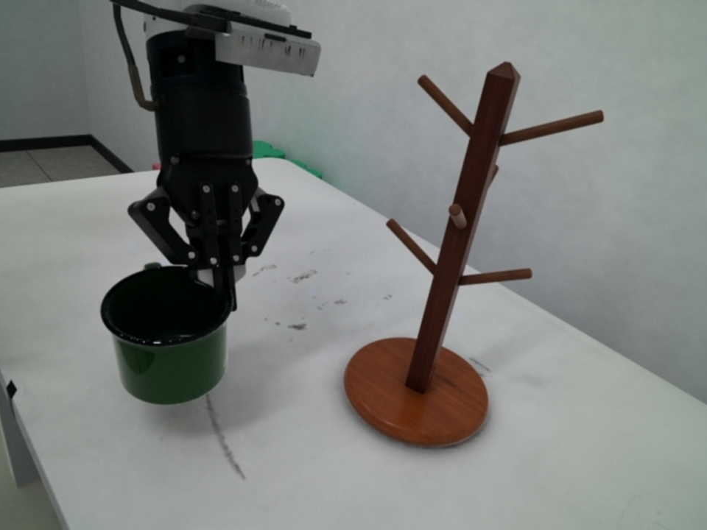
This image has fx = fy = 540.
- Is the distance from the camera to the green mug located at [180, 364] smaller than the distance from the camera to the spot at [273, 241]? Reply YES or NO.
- YES
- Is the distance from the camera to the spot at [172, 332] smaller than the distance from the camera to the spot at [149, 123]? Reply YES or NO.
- YES
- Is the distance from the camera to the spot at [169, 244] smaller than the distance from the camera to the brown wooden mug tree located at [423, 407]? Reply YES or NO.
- YES
